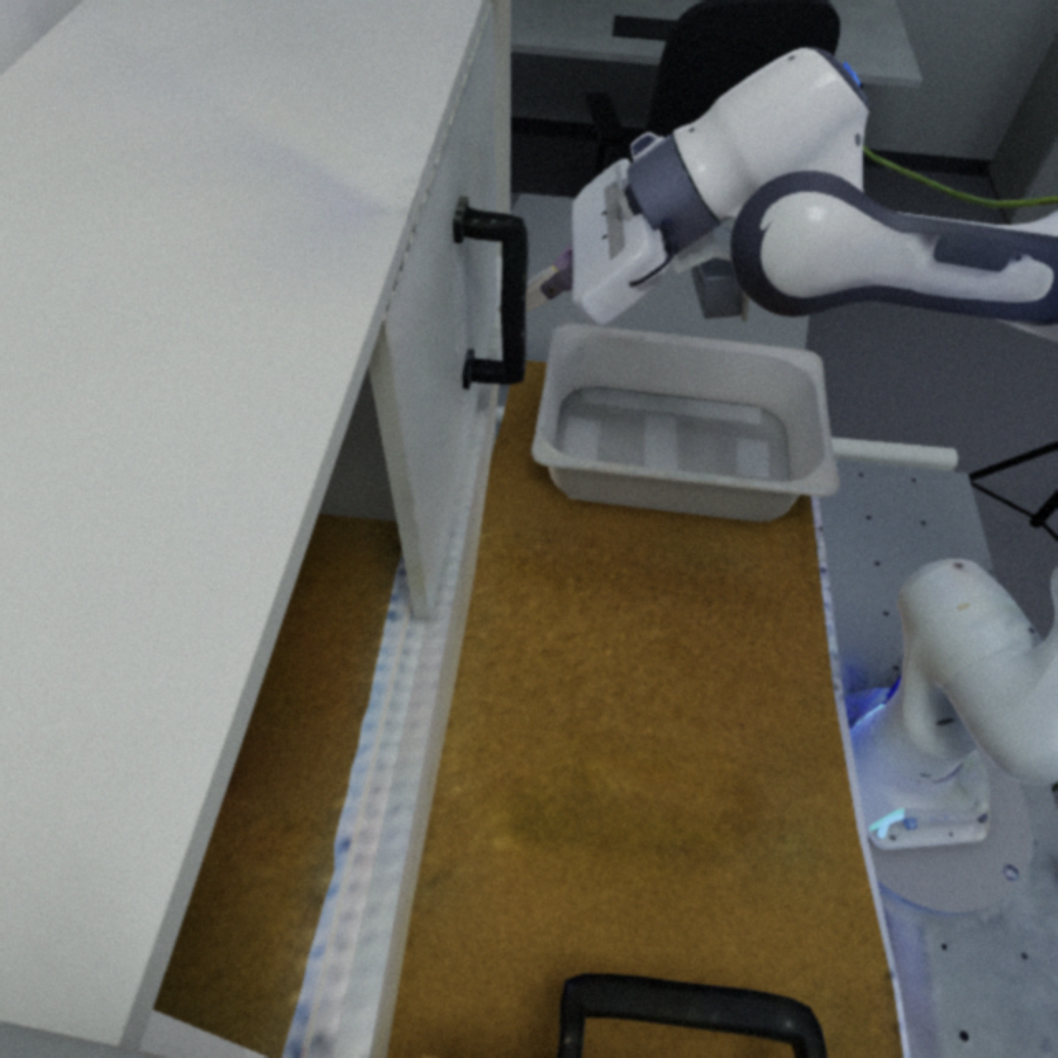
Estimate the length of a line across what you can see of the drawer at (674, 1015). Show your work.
True size ≈ 20.7 cm
Edge pixels: (559, 1015), (814, 1015)
Size in the image = 814 − 559 = 255 px
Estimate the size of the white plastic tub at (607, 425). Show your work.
True size ≈ 41.4 cm
Edge pixels: (539, 407), (831, 441)
Size in the image = √((831 − 539)² + (441 − 407)²) = 294 px
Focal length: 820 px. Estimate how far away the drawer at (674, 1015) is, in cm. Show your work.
Depth = focal length × true size / size in the image = 820 × 20.7 / 255 = 66.6 cm
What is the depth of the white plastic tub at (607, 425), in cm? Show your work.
Depth = focal length × true size / size in the image = 820 × 41.4 / 294 = 115.5 cm
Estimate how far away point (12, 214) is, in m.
0.516
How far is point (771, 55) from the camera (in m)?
2.084
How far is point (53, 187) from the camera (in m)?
0.536
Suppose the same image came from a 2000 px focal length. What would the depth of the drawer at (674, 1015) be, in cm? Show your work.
Depth = focal length × true size / size in the image = 2000 × 20.7 / 255 = 162.4 cm
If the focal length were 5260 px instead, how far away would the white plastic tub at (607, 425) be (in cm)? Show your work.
Depth = focal length × true size / size in the image = 5260 × 41.4 / 294 = 740.7 cm
